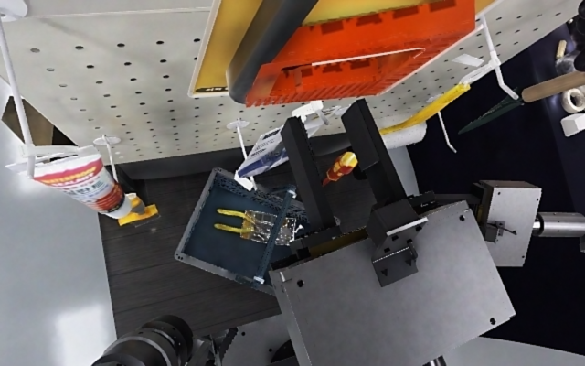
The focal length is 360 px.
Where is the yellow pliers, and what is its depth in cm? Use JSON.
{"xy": [251, 228], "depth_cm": 87.4}
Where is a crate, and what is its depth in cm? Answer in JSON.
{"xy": [209, 239], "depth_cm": 86.2}
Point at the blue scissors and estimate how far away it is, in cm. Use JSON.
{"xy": [268, 144], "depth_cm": 32.9}
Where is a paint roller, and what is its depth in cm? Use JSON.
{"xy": [401, 133], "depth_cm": 44.9}
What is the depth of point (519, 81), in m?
1.294
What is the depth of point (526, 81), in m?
1.268
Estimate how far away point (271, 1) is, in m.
0.108
